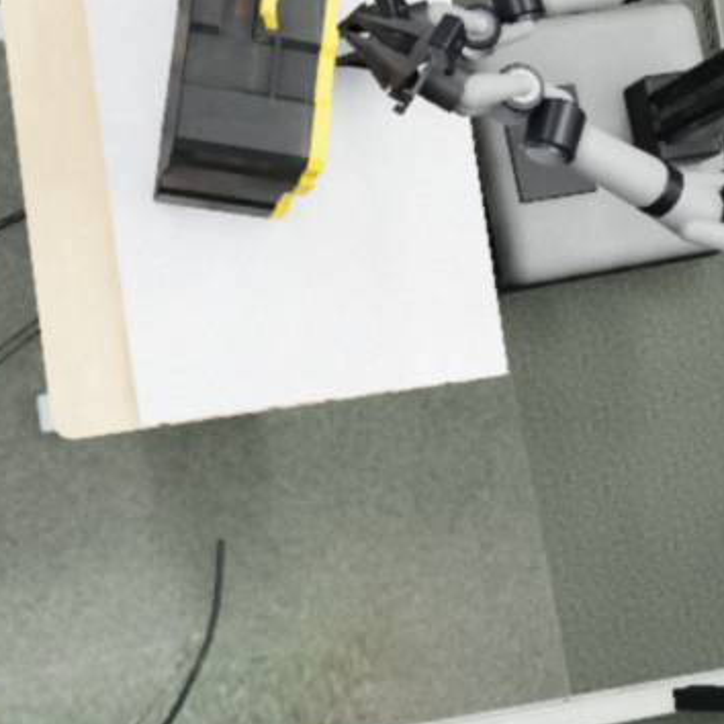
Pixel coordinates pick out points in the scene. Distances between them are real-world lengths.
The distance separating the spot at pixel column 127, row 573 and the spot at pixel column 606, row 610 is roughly 0.9 m.
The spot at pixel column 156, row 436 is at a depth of 2.2 m.
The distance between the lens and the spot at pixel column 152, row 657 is 2.1 m.
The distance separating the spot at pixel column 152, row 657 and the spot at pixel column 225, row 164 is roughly 1.1 m.
